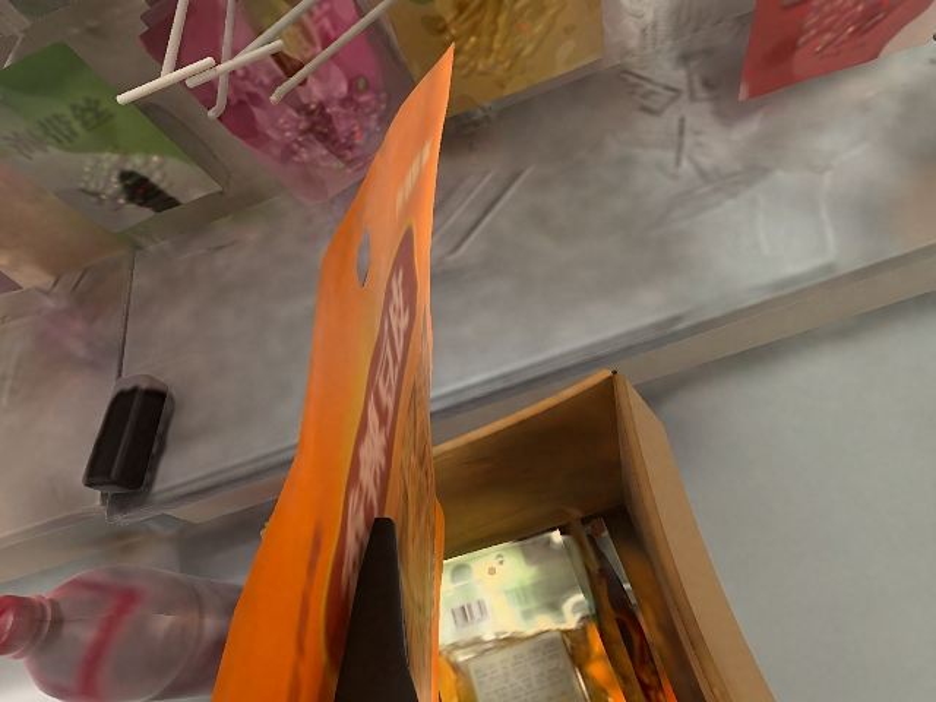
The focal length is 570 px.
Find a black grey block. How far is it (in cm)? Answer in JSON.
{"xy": [133, 448], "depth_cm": 53.4}
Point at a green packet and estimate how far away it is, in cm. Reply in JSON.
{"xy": [117, 187], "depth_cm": 49.9}
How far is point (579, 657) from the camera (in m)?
0.460
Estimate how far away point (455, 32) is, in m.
0.444
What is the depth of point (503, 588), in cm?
49.2
